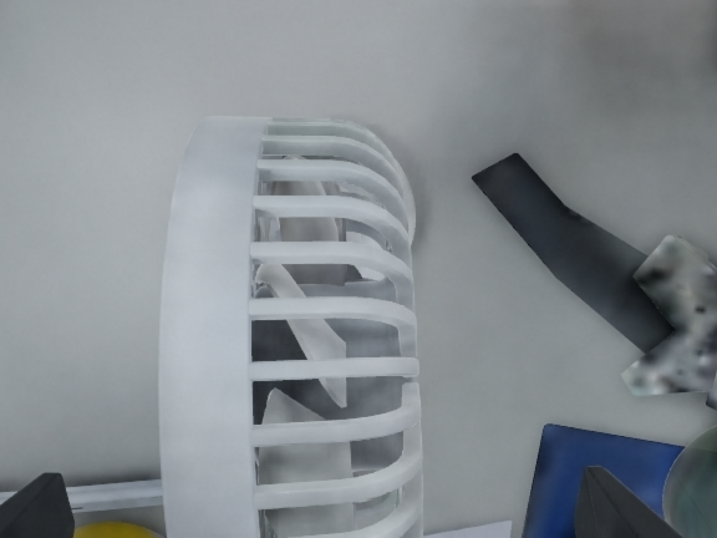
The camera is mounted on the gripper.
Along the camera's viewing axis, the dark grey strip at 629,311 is 326mm out.
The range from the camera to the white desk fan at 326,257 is 115mm.
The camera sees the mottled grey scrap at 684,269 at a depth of 317mm.
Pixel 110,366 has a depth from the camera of 334mm.
